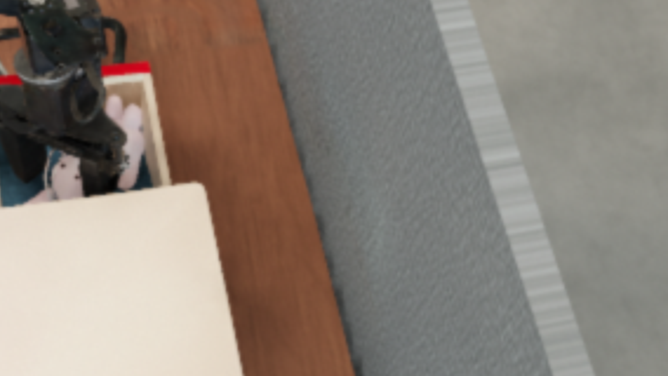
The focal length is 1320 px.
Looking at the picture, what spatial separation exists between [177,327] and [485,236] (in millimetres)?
223

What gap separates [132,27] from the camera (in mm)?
988

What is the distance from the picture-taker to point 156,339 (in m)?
0.787

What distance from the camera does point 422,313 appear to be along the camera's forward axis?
0.774 meters

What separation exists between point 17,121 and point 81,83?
53 millimetres

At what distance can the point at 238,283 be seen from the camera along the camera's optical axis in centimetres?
92.0

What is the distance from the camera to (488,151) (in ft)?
2.141

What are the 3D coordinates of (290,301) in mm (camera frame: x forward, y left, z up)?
(922, 31, -80)

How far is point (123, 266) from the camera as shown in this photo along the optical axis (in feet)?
2.628

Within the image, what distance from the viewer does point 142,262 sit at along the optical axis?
31.68 inches

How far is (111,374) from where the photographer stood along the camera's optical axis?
773mm

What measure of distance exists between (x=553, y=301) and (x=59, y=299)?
312mm

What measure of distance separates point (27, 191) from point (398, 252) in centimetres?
25.5

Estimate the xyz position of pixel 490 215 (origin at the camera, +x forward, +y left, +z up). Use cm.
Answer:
(65.1, -7.6, -1.3)

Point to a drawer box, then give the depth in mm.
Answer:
(139,276), 801 mm
